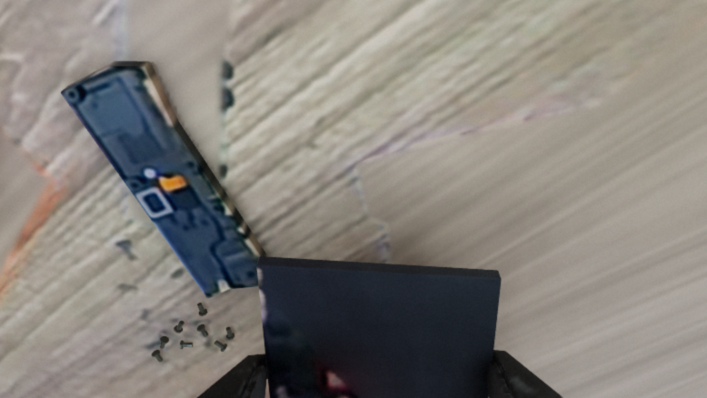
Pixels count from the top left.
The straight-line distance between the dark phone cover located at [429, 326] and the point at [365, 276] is 1.7 cm.
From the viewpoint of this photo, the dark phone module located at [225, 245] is 15.3 cm away.
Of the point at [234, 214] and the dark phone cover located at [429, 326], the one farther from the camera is the point at [234, 214].
